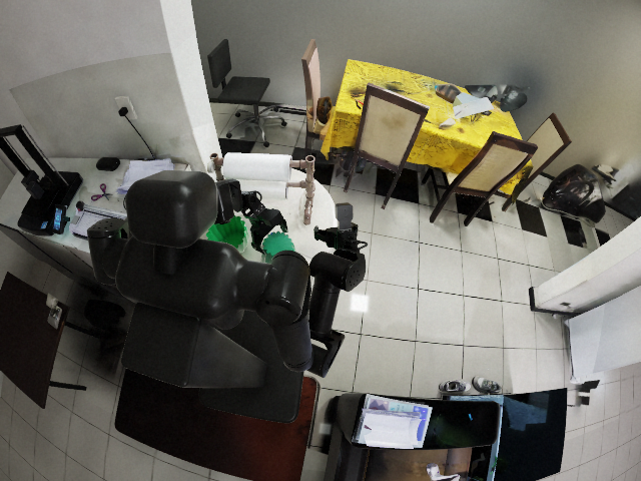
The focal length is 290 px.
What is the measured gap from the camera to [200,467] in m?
1.320

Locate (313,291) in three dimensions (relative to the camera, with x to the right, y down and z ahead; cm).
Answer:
(-1.7, 13.3, 74.4)

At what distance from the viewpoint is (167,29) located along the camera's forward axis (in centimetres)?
61.4

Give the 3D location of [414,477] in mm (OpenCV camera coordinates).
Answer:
(485, 1226, 1065)

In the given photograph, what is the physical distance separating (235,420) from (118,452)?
98.4 cm

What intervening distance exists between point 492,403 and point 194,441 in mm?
1744

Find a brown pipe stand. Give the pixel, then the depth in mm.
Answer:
(308,160), 982 mm

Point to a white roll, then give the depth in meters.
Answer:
(274,163), 0.955 meters

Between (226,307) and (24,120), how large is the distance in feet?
5.873

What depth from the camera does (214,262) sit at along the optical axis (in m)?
0.501

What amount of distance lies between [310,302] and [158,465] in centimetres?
178.4

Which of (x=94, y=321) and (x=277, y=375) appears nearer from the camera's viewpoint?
(x=277, y=375)

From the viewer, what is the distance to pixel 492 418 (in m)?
0.987

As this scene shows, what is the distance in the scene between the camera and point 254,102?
7.408 ft

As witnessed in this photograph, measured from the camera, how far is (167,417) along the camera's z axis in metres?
1.447

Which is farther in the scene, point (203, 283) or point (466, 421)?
point (466, 421)

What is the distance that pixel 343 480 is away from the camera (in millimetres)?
1036

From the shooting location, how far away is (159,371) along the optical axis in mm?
439

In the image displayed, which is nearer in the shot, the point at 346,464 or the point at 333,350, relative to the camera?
the point at 333,350
